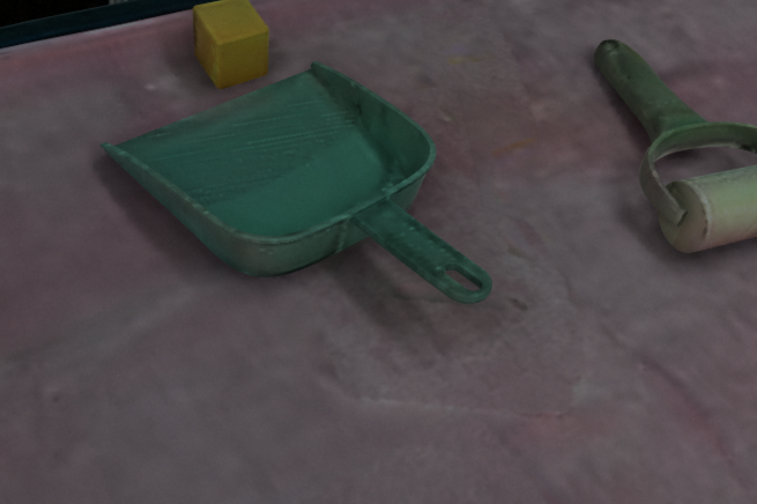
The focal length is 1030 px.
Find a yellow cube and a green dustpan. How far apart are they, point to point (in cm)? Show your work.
Yellow cube: pixel (239, 34), depth: about 57.4 cm
Green dustpan: pixel (341, 149), depth: about 57.7 cm
Offset across the image: about 8.5 cm
Depth offset = 57.7 - 57.4 = 0.3 cm
Distance = sqrt(offset across the image^2 + depth offset^2) = sqrt(8.5^2 + 0.3^2) = 8.5 cm
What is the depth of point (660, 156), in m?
0.63
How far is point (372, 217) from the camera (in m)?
0.51
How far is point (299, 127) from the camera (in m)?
0.58
